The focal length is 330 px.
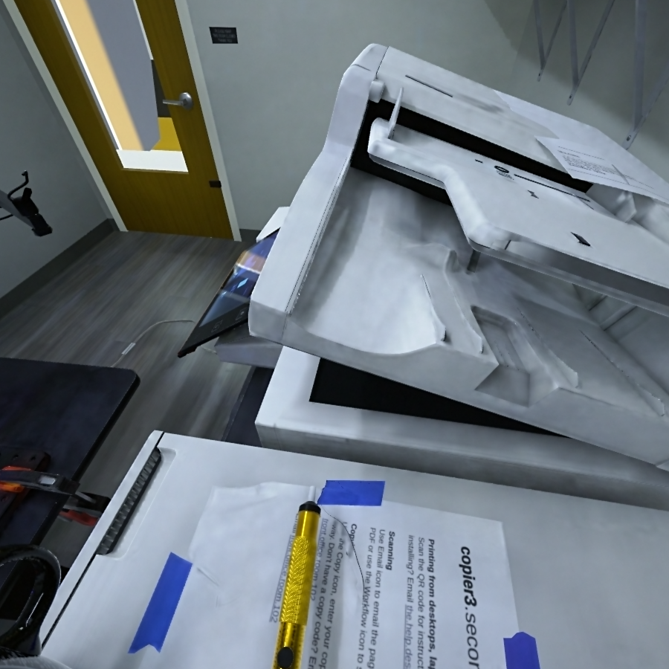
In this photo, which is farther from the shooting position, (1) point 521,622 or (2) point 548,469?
(2) point 548,469

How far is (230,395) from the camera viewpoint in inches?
63.15

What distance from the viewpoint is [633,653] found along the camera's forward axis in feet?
0.800

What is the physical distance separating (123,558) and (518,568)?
1.135 ft

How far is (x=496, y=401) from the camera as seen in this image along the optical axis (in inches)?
10.66

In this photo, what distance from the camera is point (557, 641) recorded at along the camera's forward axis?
0.249 meters

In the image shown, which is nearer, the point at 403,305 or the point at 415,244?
the point at 403,305

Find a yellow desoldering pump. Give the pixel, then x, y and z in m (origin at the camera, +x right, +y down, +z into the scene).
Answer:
[299, 574], at (-0.025, 0.178, 0.245)

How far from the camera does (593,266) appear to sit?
221mm

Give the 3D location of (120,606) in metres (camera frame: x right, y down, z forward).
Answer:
(-0.176, 0.223, 0.270)

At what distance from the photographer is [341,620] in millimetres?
261

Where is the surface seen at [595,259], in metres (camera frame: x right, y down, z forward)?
(0.175, -0.050, 0.225)

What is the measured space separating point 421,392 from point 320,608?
0.229m

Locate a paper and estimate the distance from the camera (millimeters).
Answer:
(586,163), 396 millimeters

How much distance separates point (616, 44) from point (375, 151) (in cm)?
98.5

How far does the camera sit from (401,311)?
295 millimetres

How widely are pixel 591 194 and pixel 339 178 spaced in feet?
1.076

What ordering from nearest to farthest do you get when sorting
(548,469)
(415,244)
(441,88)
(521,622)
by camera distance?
(521,622)
(548,469)
(415,244)
(441,88)

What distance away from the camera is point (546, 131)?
1.506ft
